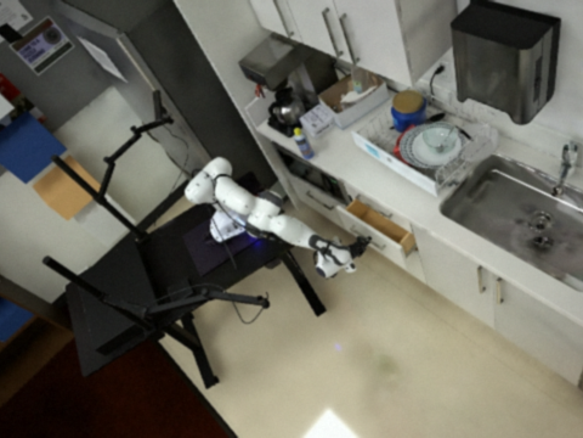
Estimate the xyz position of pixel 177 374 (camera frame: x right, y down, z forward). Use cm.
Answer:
(-71.7, 98.2, 323.0)

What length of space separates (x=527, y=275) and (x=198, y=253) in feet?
5.150

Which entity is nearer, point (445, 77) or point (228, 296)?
point (228, 296)

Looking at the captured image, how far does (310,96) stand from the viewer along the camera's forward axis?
2.800 metres

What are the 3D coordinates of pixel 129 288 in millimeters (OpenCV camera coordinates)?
(-798, 345, 2531)

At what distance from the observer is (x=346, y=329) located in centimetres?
299.9

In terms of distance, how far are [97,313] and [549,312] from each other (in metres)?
2.061

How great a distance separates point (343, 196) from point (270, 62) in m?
0.826

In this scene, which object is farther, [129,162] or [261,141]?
[129,162]

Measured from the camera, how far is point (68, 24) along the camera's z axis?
2.736 m

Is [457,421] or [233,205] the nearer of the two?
[233,205]

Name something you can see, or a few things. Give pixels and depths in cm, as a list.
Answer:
- open cardboard box (374, 97): 265.4 cm
- small white package (317, 127): 270.5 cm
- white dish rack (424, 183): 221.4 cm
- blue jar (417, 116): 243.2 cm

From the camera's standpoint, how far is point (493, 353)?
2.622m

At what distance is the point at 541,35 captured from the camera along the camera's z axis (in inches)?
64.28

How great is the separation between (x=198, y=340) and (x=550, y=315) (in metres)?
2.101

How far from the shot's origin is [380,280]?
309.8cm

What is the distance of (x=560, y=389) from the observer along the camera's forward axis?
241.5 centimetres

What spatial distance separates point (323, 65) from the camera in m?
2.710
